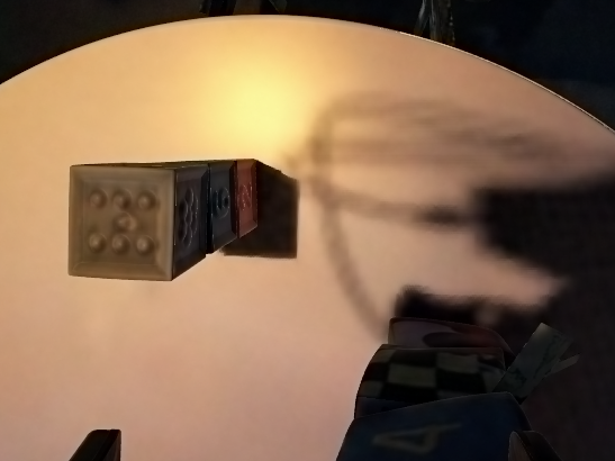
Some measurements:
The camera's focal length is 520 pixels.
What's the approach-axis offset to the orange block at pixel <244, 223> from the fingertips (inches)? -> 9.9 inches
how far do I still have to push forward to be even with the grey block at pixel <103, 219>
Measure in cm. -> 12.9 centimetres
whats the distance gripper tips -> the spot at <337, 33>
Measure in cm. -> 31.8 centimetres
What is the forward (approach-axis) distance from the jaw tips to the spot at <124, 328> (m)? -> 0.291 metres
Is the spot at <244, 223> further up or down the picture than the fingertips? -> up
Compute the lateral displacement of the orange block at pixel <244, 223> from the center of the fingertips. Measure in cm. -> 5.0 centimetres to the left
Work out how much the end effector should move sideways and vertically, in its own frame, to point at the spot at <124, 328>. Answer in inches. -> 6.1 inches to the left and 3.8 inches down
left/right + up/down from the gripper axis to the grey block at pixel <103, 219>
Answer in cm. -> 10.3 centimetres to the left and 2.8 centimetres up
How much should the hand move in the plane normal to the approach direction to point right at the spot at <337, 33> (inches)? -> 0.7 inches to the right and 5.6 inches up
